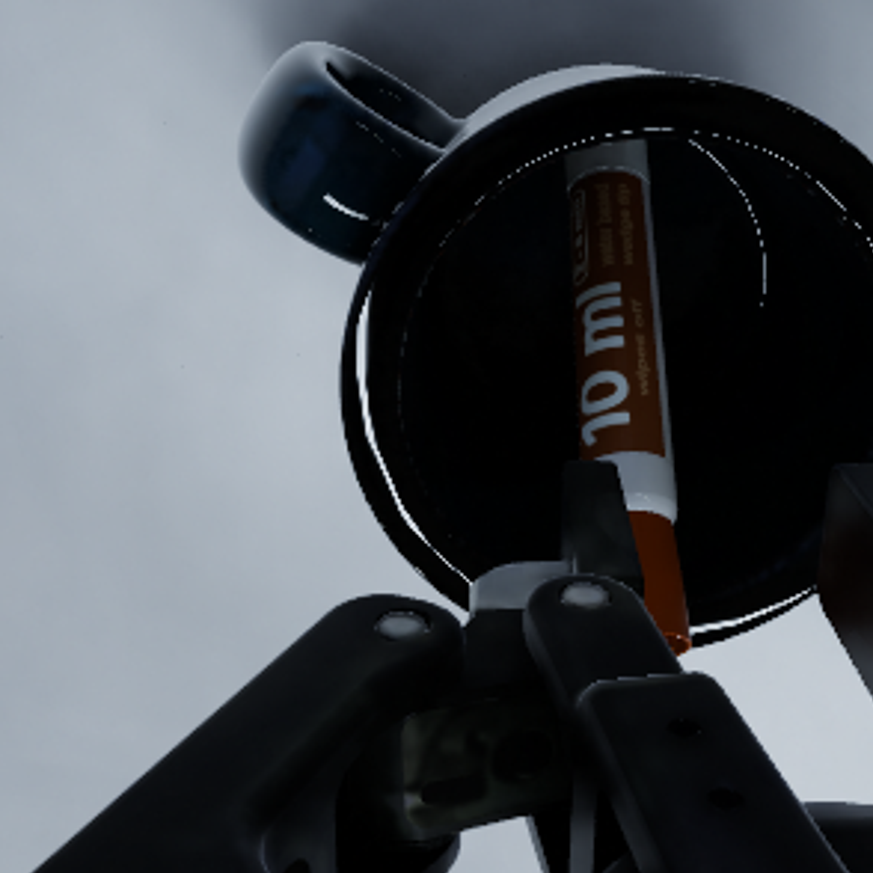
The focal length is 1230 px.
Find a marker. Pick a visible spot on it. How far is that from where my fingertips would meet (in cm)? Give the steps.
Where the fingertips would meet: pixel (716, 527), depth ≈ 17.3 cm
Marker: pixel (622, 289), depth ≈ 23.6 cm
Ahead = object depth − fingertip depth = 23.6 − 17.3 = 6.3 cm
Right of the fingertips ≈ -1.0 cm
Down from the fingertips ≈ -3.9 cm
Total distance = √(ahead² + right² + down²) = √(6.3² + (-1.0)² + (-3.9)²) = 7.5 cm
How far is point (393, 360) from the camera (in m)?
0.205
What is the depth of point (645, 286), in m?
0.239
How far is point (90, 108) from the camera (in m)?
0.276
